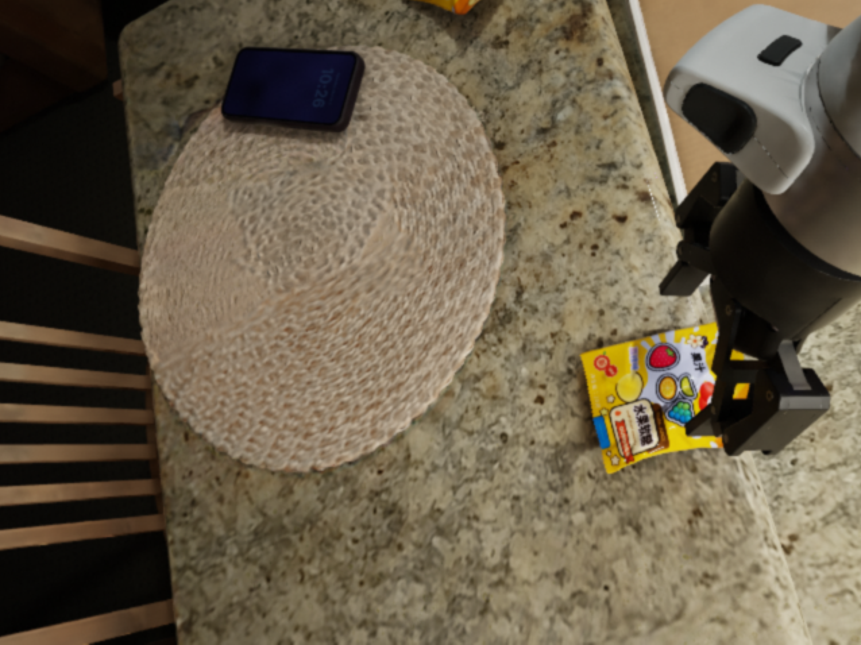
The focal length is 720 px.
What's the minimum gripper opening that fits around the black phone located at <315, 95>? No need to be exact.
0.08 m
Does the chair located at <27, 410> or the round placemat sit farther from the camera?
the chair
